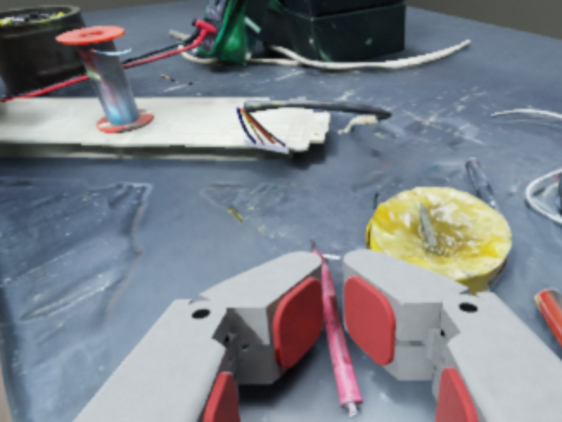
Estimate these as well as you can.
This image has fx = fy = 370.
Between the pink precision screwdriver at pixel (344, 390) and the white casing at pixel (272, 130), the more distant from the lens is the white casing.
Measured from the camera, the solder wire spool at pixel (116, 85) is 30 cm away.
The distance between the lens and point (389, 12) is 47 cm.
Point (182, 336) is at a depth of 11 cm.
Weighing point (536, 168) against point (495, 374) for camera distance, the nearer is point (495, 374).
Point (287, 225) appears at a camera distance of 23 cm.
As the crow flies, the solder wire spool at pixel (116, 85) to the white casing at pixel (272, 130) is 12 cm.
